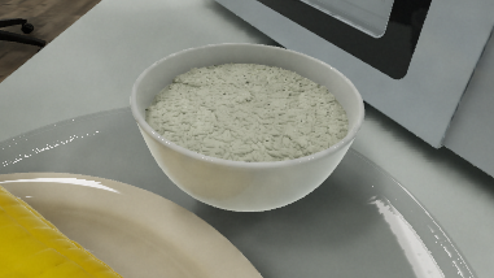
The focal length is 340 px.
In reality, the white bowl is 0.083 m wide.
